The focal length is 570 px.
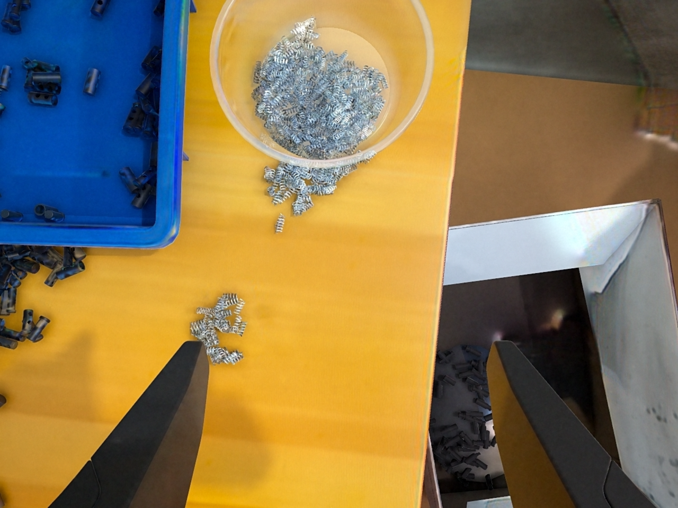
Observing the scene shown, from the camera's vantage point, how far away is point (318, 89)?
39.5 cm

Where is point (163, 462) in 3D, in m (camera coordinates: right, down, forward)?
(-0.032, 0.039, 0.106)

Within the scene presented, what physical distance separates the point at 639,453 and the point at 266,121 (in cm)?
60.0

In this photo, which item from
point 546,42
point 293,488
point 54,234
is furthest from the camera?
point 546,42

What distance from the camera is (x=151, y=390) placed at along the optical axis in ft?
0.374

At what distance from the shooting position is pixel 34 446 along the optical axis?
1.333 feet

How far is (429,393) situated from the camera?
398mm

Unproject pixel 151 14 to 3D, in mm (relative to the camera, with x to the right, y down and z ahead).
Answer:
(-137, -175, 420)

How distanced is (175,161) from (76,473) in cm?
23.3

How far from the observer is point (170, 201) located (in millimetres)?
351

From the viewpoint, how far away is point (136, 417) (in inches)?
4.25

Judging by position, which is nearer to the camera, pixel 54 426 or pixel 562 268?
pixel 54 426

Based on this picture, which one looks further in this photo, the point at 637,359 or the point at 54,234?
the point at 637,359

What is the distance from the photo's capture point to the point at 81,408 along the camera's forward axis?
16.01 inches

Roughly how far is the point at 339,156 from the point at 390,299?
10.6cm

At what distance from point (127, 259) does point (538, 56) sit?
2.340 feet

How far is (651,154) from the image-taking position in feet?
2.961
